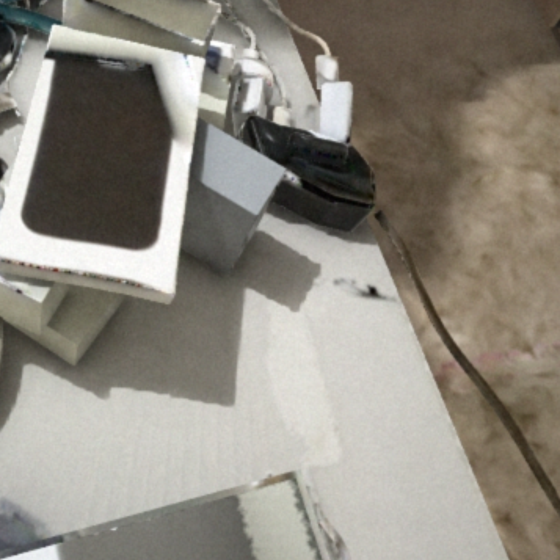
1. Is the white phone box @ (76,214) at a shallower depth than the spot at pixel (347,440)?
yes
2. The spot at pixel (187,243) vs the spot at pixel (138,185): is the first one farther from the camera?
yes
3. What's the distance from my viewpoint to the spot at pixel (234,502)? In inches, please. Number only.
20.7
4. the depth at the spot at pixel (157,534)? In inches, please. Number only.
20.1
